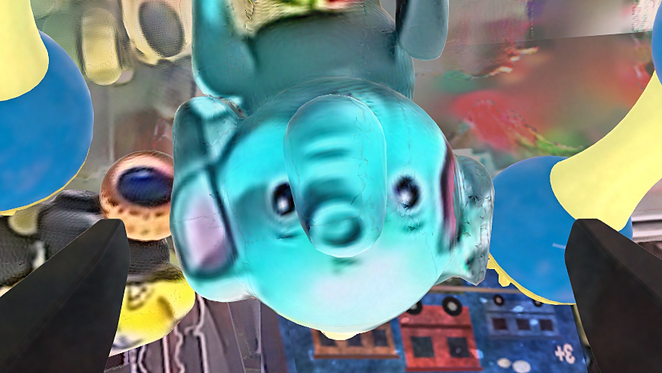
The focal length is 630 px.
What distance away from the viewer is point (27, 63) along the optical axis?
6.51 inches

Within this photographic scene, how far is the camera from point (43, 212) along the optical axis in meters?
0.249

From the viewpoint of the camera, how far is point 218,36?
13.8 cm

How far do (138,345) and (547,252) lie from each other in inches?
6.42

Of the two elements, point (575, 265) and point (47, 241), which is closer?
point (575, 265)

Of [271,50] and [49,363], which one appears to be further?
[271,50]

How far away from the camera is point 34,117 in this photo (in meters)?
0.170

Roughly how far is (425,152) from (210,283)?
2.08 inches

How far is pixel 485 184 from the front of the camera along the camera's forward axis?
5.35 inches

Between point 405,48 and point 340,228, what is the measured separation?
2.44 inches

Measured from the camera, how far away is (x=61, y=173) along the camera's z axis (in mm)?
185

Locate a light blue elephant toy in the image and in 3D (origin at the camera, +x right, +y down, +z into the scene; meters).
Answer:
(331, 199), at (0.000, 0.002, 0.091)

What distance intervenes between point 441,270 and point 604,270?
0.031 metres

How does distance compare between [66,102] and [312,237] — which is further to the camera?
[66,102]

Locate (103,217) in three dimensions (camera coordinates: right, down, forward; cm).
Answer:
(-9.3, 1.3, 25.5)

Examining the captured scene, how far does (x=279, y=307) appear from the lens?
12.6 cm

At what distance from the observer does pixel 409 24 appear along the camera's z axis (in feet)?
0.441

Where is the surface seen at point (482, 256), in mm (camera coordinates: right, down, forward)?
(33, 15, 139)
